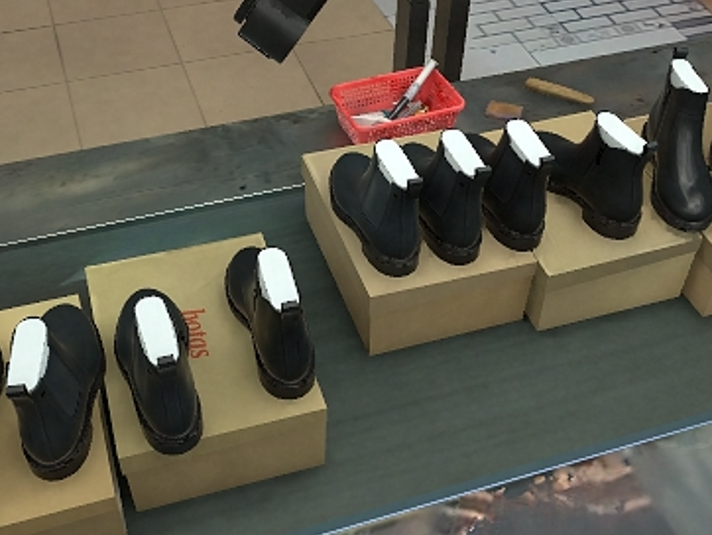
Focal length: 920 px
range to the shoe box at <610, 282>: 138 centimetres
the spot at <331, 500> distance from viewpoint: 119 centimetres
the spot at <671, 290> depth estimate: 145 centimetres
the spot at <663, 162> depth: 142 centimetres
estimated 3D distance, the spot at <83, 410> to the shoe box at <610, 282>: 78 centimetres
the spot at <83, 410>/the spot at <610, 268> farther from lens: the spot at <610, 268>
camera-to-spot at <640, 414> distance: 130 centimetres
